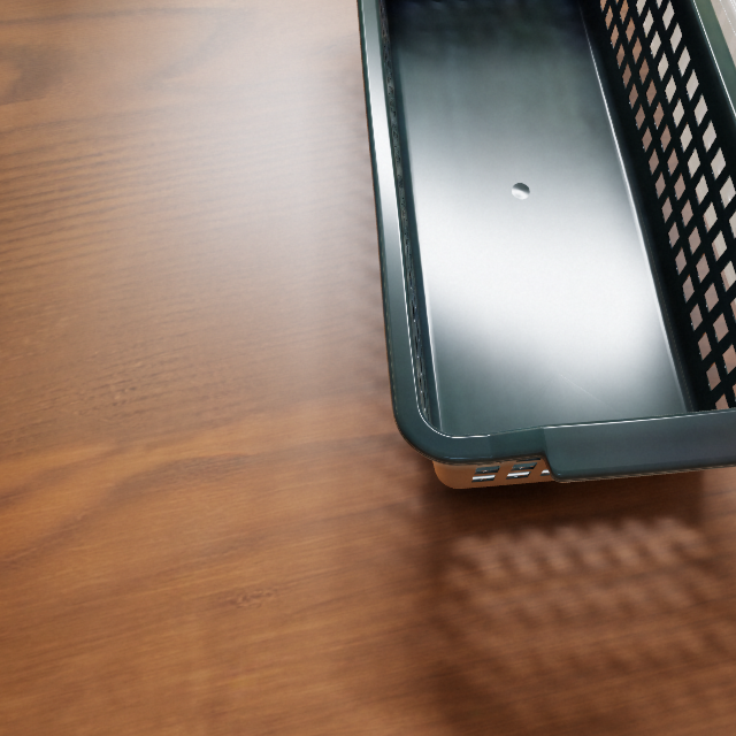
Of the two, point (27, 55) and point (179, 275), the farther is point (27, 55).
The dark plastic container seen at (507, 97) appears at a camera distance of 37.8 centimetres.
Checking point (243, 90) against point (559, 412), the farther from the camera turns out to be point (243, 90).
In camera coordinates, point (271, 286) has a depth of 34.7 centimetres.
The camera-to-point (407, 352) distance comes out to 23.5 centimetres.
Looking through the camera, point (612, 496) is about 30.4 centimetres away.
